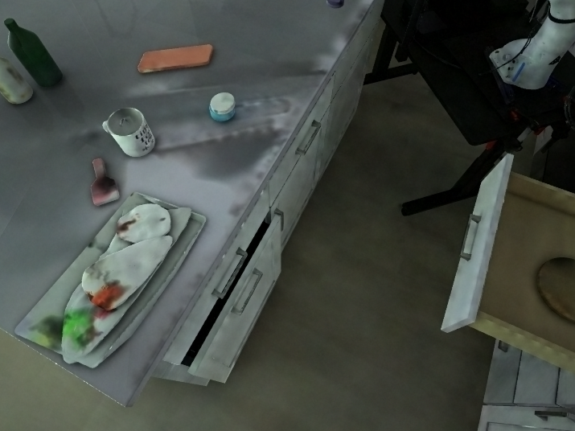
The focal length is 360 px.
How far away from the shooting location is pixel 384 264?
1.81 meters

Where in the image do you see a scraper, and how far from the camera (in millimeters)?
(104, 186), 884 millimeters

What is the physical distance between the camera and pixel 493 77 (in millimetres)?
1363

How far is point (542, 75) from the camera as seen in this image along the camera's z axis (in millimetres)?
1250

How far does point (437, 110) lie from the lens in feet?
7.50

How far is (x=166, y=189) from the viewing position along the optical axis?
0.90 metres

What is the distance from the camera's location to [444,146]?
7.064 feet

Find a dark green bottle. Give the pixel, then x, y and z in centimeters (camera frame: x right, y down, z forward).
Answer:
[28, 57], at (-71.1, -43.4, 95.9)

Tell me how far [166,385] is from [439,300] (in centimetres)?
131.0

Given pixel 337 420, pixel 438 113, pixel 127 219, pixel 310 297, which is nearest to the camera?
pixel 127 219

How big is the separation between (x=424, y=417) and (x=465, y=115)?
122.2 centimetres

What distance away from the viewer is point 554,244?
104.5 centimetres

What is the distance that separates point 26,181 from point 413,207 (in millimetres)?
1642

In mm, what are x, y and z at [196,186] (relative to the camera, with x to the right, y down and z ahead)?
(-232, -75, 905)

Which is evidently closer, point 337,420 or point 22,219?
point 22,219

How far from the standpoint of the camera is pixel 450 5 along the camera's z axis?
5.196 feet

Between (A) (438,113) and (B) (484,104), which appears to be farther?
(A) (438,113)

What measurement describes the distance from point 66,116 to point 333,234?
1294 millimetres

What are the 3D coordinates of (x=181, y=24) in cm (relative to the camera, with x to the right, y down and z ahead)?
(-36.1, -64.9, 119.7)

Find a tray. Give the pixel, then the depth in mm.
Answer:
(43, 320), 734 mm
